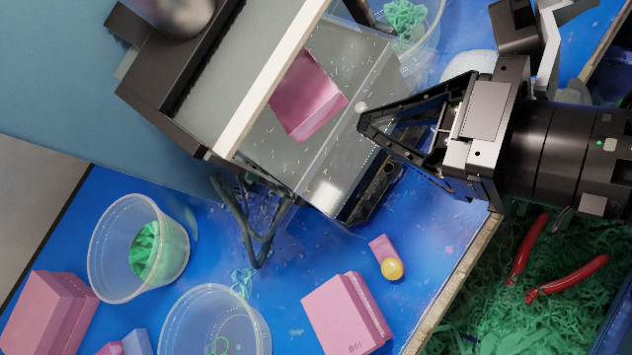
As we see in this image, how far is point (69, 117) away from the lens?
33.2 cm

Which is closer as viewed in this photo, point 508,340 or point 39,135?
point 39,135

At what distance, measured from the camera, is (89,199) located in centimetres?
66.9

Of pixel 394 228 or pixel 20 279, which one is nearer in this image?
pixel 394 228

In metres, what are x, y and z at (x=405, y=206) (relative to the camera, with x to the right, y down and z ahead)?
(0.093, 0.030, 0.410)

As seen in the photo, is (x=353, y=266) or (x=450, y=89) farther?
(x=353, y=266)

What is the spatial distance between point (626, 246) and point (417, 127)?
0.818ft

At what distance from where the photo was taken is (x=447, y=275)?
372mm

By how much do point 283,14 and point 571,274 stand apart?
39.1 cm

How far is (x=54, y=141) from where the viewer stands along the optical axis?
13.08 inches

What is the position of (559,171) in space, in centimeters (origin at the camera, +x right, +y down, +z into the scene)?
(12.0, -0.3, 19.4)

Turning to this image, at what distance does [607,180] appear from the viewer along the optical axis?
0.183 m

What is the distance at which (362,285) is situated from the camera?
39.3cm

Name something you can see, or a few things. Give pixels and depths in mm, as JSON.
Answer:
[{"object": "red curved rod", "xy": [579, 277], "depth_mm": 409}, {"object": "clear tub", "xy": [173, 251], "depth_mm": 486}]

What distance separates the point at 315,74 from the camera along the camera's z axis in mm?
287

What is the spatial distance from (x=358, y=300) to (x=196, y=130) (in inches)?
8.68

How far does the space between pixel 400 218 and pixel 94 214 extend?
514mm

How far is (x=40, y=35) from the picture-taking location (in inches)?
11.45
